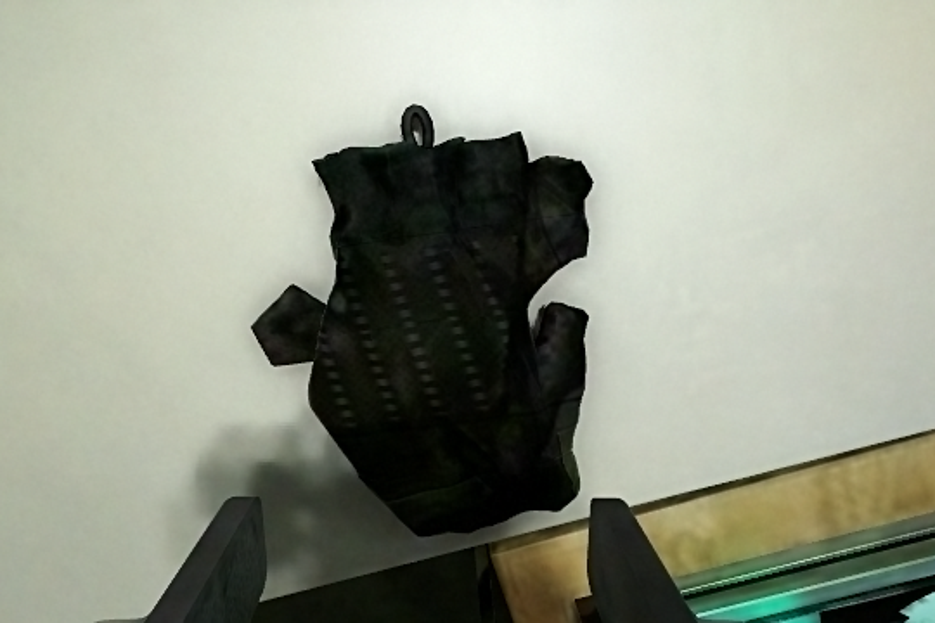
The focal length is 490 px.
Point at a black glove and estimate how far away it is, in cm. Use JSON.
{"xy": [412, 301], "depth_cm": 19.0}
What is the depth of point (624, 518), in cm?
9.2
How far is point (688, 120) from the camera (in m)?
0.197
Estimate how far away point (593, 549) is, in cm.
10.0
